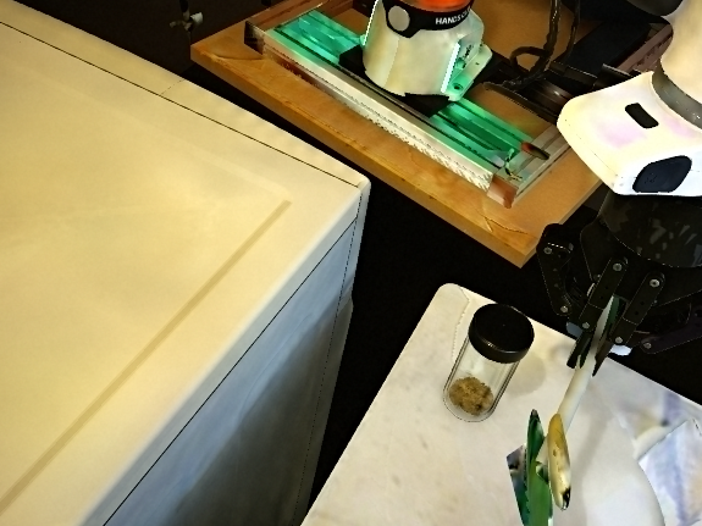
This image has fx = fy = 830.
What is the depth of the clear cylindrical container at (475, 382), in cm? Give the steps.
Physical size: about 4.6 cm
Endpoints: (451, 370), (501, 395)
Apparent size = sqrt((501 - 451)^2 + (395 - 370)^2) = 56 px
Depth = focal length * physical size / apparent size = 830 * 4.6 / 56 = 68.2 cm
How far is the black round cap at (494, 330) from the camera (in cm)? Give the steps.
Physical size: about 4.9 cm
Endpoints: (472, 319), (529, 347)
Apparent size = sqrt((529 - 472)^2 + (347 - 319)^2) = 64 px
Depth = focal length * physical size / apparent size = 830 * 4.9 / 64 = 63.5 cm
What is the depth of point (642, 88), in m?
0.461
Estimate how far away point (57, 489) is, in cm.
51.2
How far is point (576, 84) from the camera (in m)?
1.350
